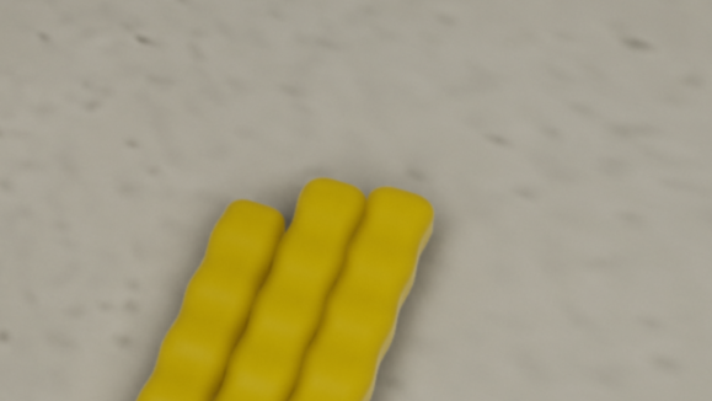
### How far off is the surface at (165, 207) from the surface at (68, 303) in mm? Return JSON.
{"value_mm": 25}

### At what distance from the camera does the surface at (470, 314) appear in mm? Return JSON.
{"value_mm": 277}

### I'd like the distance from the camera to the surface at (97, 271). Report lengths in mm. Return JSON.
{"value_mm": 281}

### In this image, is the surface at (508, 162) over 100 millimetres away from the camera? Return JSON.
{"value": true}

### Kindly provide the distance between the surface at (508, 162) and the surface at (285, 203). Report lengths in mm. Return JSON.
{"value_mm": 41}

